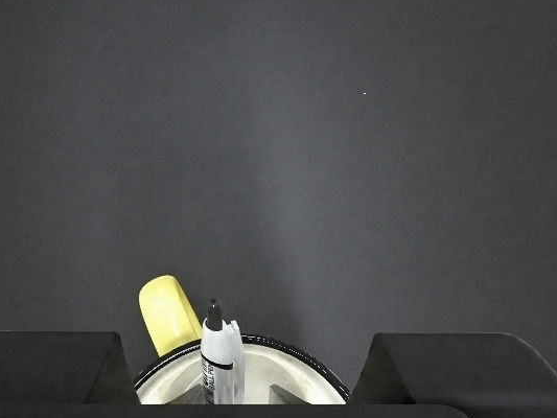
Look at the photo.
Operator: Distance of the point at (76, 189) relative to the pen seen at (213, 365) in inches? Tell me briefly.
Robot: About 6.3 in.
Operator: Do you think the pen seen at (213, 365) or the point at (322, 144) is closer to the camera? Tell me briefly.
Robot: I'd say the pen seen at (213, 365).
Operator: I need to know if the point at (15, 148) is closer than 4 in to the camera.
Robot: no
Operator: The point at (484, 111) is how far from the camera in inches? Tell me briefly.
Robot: It's 11.1 in away.
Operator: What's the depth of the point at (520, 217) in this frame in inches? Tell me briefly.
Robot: Approximately 10.4 in.
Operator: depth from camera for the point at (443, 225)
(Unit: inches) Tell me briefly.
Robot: It's 10.1 in away.
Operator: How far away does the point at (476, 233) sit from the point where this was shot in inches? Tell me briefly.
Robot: Close to 10.2 in.
